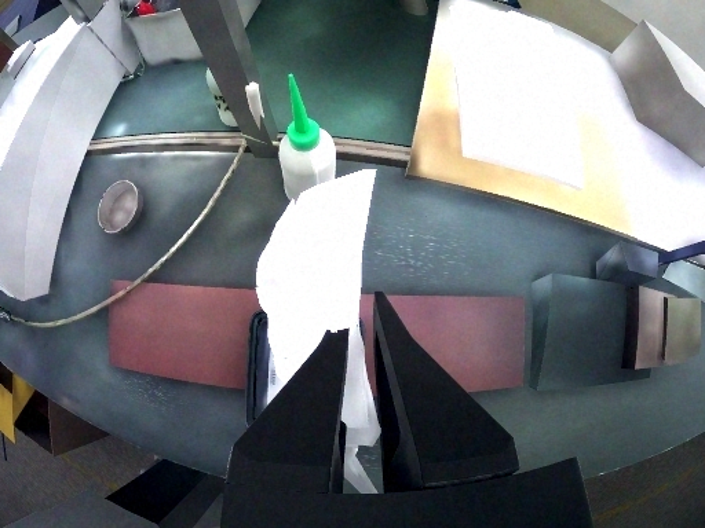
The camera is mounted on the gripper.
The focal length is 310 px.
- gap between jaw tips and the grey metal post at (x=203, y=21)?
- 225 millimetres
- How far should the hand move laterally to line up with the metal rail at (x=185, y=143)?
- left 233 millimetres
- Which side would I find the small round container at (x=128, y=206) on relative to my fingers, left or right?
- left
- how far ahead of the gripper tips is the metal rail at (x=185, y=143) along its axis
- 300 millimetres
